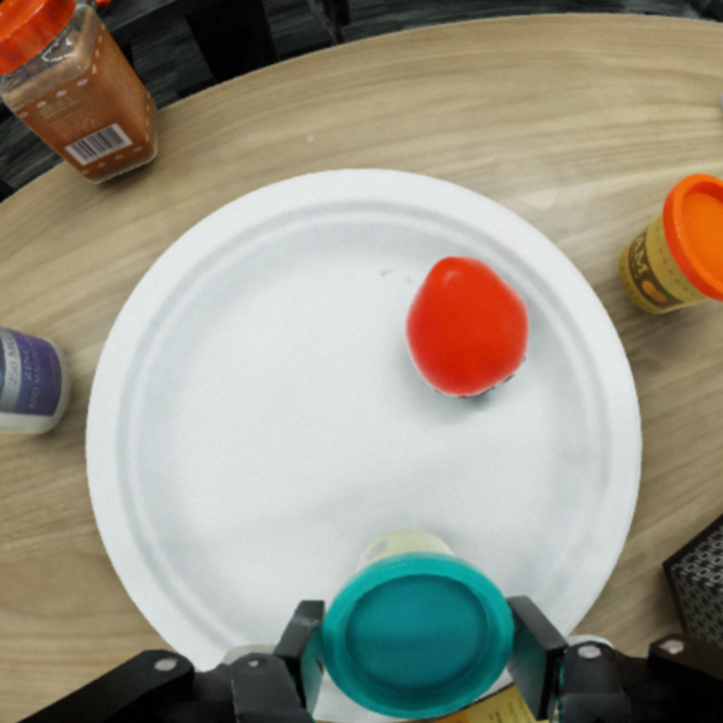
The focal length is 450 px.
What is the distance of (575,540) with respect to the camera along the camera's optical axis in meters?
0.147

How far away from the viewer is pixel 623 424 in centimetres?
14.6

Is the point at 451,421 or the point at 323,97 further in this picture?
the point at 323,97

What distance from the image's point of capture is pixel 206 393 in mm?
174

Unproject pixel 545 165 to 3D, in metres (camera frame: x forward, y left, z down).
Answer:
(0.186, -0.086, -0.094)

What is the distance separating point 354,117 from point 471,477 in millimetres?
171

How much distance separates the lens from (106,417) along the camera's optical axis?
0.505ft

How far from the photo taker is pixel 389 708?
94 mm

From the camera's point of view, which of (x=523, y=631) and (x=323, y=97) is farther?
(x=323, y=97)

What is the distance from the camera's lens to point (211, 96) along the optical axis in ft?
0.657

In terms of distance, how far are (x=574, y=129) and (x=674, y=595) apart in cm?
23.3

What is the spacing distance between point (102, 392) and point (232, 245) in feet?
0.252

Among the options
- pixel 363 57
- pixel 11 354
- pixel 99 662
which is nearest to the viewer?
pixel 11 354

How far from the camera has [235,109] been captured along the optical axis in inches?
7.79

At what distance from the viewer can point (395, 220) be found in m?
0.167

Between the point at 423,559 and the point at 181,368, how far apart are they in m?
0.125

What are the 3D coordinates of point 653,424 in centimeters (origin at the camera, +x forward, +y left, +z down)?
(16.6, -12.8, 2.8)
